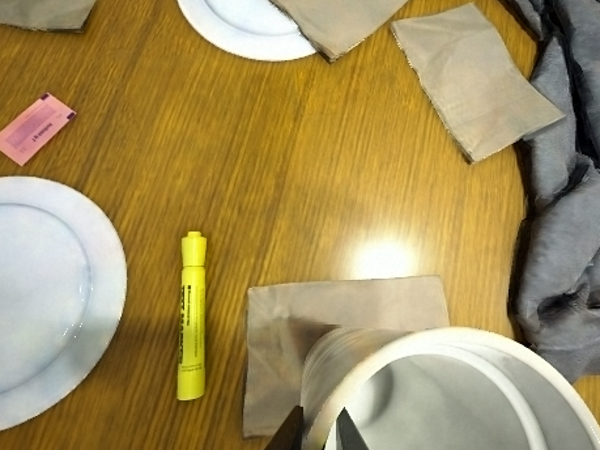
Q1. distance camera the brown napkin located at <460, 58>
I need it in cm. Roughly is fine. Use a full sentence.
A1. Along the camera's viewing axis, the brown napkin located at <460, 58> is 31 centimetres out.

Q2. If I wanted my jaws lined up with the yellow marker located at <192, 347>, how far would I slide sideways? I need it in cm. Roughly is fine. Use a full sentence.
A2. Lining my fingers up with the yellow marker located at <192, 347> takes a sideways move of 9 centimetres left.

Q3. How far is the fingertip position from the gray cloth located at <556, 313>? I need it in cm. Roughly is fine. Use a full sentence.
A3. The straight-line distance between the gripper tips and the gray cloth located at <556, 313> is 23 centimetres.

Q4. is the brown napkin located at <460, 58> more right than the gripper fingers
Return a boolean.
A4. True

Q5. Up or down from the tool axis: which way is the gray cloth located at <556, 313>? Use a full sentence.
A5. In gripper coordinates, the vertical direction toward the gray cloth located at <556, 313> is down.

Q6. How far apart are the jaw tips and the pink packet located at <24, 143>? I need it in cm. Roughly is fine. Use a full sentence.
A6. Distance from the claw tips to the pink packet located at <24, 143> is estimated at 32 centimetres.

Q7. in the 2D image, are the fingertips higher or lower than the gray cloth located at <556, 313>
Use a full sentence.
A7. The fingertips are lower in the 2D image.

